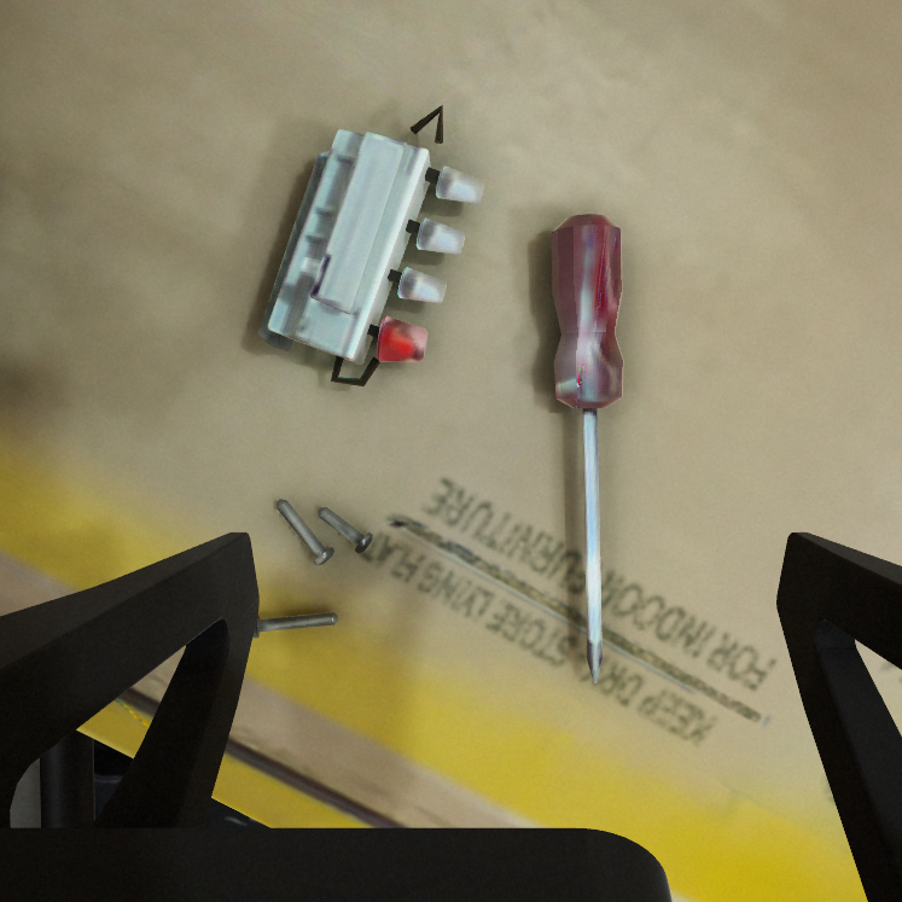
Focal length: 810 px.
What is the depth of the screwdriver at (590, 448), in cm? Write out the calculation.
Physical span ≈ 13.8 cm
Opposite edges: (585, 214), (596, 683)
Span in the image = √((596 - 585)² + (683 - 214)²) = 469 px
Distance = focal length · physical span / span in the image = 810 · 13.8 / 469 = 23.8 cm
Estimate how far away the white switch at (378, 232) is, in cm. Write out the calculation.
Physical span ≈ 6.1 cm
Opposite edges: (334, 354), (411, 145)
Span in the image = √((411 - 334)² + (354 - 145)²) = 223 px
Distance = focal length · physical span / span in the image = 810 · 6.1 / 223 = 22.2 cm
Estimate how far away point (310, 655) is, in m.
0.25
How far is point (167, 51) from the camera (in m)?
0.24
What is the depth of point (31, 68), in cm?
24.2
